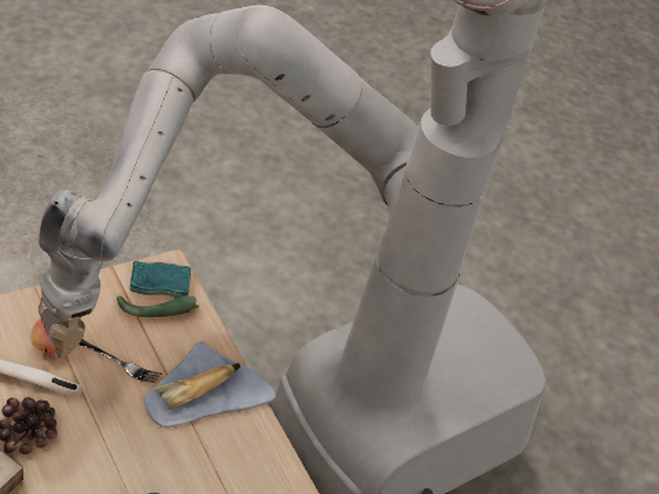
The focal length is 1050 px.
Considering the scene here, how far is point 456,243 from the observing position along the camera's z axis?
1779mm

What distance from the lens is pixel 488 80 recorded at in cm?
157.4

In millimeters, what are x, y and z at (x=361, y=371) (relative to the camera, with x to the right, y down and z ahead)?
(63, 242, 2040)

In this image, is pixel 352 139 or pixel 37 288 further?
pixel 37 288

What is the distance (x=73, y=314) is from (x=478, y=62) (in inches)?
29.70

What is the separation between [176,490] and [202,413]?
0.508 ft

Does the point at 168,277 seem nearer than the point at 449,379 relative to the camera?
Yes

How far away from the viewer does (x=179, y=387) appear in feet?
6.130

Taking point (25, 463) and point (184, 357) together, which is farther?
point (184, 357)

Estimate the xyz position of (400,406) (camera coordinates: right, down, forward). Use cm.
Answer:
(14.1, 31.9, 209.1)

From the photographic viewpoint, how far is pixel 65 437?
1798 millimetres

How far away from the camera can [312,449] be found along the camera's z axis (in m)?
2.219

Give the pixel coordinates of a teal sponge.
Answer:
(150,273)

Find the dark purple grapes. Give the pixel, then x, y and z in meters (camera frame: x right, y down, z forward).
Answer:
[51,431], at (-0.469, 0.311, 1.778)

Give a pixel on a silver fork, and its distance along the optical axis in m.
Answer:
(135, 373), 1.909 m

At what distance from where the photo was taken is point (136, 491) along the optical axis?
5.749 feet

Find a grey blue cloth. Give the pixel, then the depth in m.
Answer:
[246,387], 1.926 m

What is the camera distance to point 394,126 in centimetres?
181.7

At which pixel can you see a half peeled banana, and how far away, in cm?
[184,389], 186.1 cm

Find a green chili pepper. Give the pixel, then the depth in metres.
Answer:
[180,303], 2.004 metres

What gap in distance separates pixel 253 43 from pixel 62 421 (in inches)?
28.90

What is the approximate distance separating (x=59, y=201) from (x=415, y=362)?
29.99 inches

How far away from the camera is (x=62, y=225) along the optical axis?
5.178 feet
